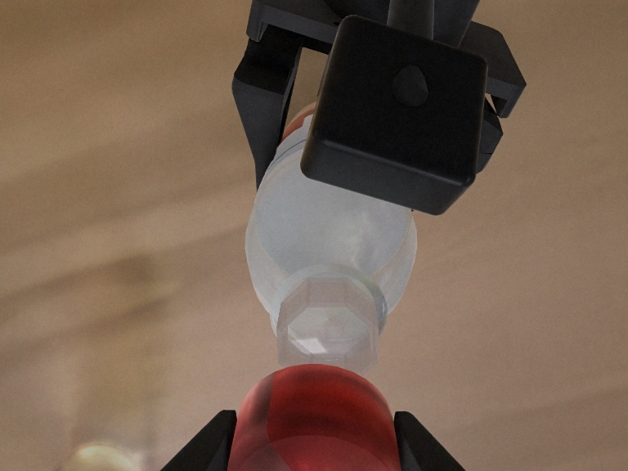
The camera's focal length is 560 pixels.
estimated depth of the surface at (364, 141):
130 millimetres
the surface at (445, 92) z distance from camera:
140 millimetres
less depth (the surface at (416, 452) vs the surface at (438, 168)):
the surface at (416, 452)
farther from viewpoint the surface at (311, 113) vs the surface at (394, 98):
the surface at (311, 113)
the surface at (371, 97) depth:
135 millimetres
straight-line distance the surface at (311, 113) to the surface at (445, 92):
146 millimetres
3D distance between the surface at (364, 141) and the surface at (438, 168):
19 millimetres
